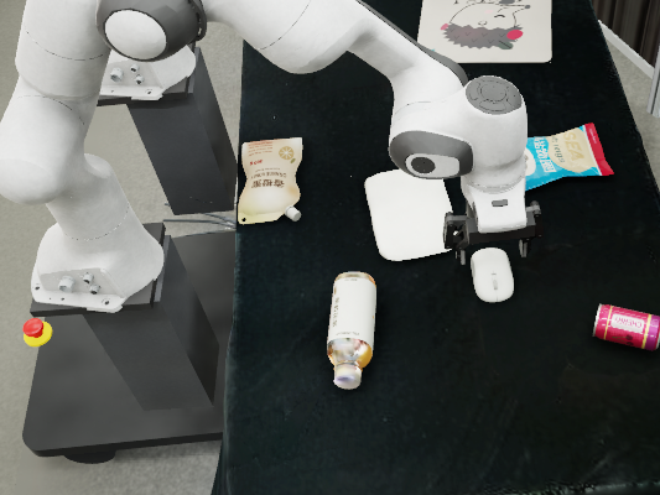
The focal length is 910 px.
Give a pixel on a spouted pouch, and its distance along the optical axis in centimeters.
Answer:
(258, 198), 158.1 centimeters

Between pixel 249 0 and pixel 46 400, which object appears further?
pixel 46 400

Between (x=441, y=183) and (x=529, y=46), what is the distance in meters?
0.391

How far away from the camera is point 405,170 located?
1.198 meters

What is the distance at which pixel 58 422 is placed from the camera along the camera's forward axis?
204.8 cm

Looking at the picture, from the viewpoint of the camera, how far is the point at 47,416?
206.2 centimetres

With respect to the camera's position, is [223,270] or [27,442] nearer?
[27,442]

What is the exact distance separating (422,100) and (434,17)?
0.719 meters

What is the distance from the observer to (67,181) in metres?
1.249

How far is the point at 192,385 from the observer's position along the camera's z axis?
1.725 metres

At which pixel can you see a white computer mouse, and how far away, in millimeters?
(498, 269), 1407 millimeters

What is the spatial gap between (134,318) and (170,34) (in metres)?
0.669

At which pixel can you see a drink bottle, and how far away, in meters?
(352, 296), 1.372 meters

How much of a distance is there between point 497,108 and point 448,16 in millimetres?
780

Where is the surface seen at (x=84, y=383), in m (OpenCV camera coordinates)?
(-0.560, 0.310, 2.102)

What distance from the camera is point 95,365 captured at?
83.76 inches

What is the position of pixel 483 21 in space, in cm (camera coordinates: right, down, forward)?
(30.6, -45.0, 181.5)

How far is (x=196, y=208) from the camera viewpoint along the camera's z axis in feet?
6.865

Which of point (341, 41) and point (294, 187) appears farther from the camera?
point (294, 187)

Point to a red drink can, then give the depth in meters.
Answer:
(625, 332), 1.297 meters

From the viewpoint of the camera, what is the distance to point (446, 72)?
1221mm
